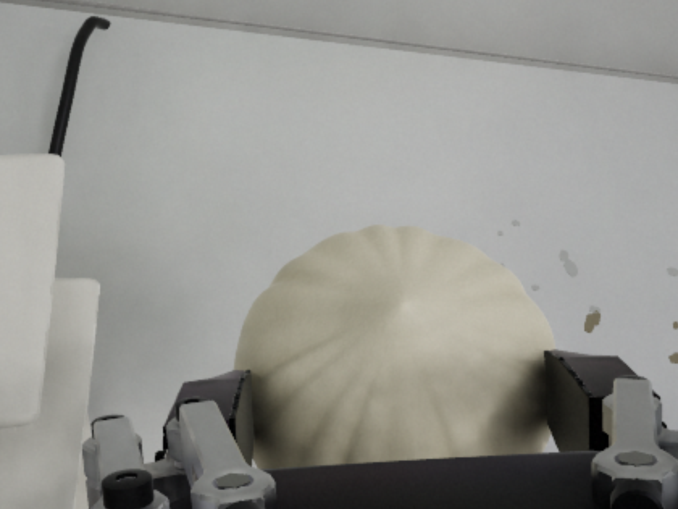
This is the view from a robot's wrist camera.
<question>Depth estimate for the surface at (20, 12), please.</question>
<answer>56.5cm</answer>
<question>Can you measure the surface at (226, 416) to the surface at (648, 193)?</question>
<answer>35.6cm</answer>
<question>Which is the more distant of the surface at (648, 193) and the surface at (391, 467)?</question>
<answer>the surface at (648, 193)</answer>
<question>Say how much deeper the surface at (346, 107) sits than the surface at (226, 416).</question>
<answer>34.0cm</answer>
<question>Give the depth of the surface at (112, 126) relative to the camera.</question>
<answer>51.7cm</answer>
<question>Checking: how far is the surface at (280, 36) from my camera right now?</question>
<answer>54.7cm</answer>
